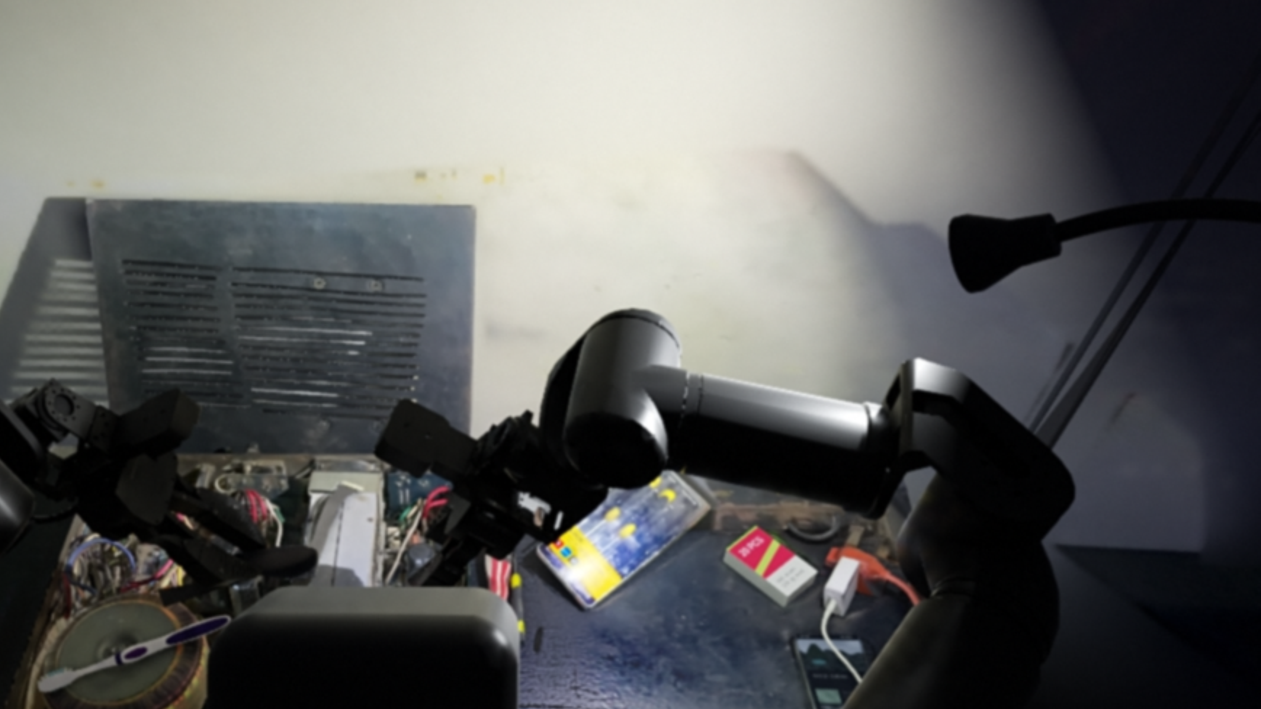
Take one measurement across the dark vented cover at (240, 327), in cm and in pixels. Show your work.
Real span ~ 45.5 cm
Opposite edges: (100, 325), (473, 331)
Span in pixels = sqrt((473 - 100)**2 + (331 - 325)**2) = 373 px
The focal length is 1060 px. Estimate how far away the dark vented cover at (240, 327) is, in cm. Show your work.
Depth = focal length * real span / span in pixels = 1060 * 45.5 / 373 = 129.3 cm
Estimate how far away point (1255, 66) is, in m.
1.104
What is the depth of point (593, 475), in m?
0.757
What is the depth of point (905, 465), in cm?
70.3
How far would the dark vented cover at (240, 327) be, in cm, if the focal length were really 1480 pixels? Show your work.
Depth = focal length * real span / span in pixels = 1480 * 45.5 / 373 = 180.5 cm
